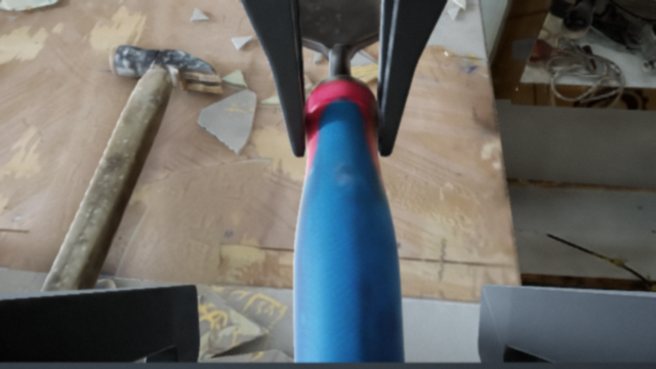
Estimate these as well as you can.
Q1. Give me the range from the camera to the tangled cord @ (581, 53). In cm, please. A rough figure will do.
A1. approximately 79 cm

Q2. Depth estimate for the grey shard @ (234, 109), please. In cm, please. A rough figure will do.
A2. approximately 39 cm

Q3. Can you tell how far the wooden handled hammer @ (137, 130) is from the camera in cm? A rough figure will do.
A3. approximately 35 cm

Q4. What's the as-the-crow-flies distance from the tangled cord @ (581, 53) to the thin dark cable @ (618, 261) in cm? A rough figure will do.
A4. approximately 71 cm

Q5. Which one is deeper in the image, pixel (385, 98) or pixel (589, 235)?
A5. pixel (589, 235)

